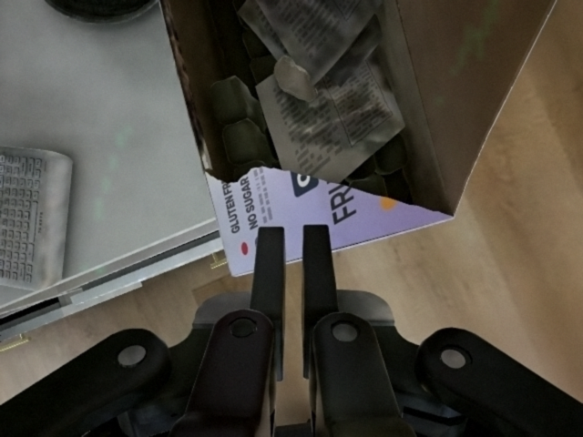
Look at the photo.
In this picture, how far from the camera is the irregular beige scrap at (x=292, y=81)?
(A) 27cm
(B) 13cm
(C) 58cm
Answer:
A
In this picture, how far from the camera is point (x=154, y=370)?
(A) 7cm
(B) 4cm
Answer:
A
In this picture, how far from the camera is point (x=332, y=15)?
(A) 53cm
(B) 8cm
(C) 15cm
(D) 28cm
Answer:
D
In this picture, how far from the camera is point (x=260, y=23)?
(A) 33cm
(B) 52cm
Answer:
A
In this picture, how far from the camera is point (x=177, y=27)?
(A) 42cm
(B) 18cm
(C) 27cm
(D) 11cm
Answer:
C
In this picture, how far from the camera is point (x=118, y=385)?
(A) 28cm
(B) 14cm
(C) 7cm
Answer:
C
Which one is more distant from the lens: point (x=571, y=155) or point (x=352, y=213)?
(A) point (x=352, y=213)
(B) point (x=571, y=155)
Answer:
B
